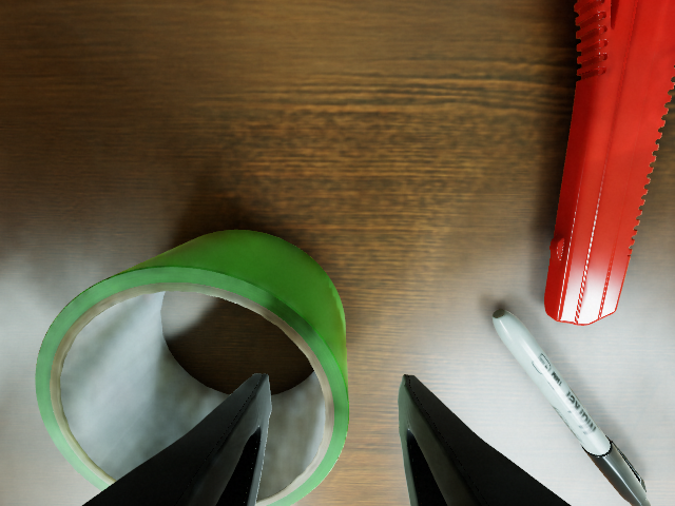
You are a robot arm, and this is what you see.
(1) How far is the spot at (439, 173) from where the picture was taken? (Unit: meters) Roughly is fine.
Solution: Approximately 0.11 m.
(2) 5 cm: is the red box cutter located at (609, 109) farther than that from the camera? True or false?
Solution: True
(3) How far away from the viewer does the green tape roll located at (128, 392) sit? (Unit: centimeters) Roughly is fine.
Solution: The camera is 11 cm from the green tape roll located at (128, 392).
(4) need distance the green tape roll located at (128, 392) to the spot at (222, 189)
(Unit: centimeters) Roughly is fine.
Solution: Best guess: 8 cm.
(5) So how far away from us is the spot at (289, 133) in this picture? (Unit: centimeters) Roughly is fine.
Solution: I'd estimate 11 cm.
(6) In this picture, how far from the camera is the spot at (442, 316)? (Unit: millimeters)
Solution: 130 mm.
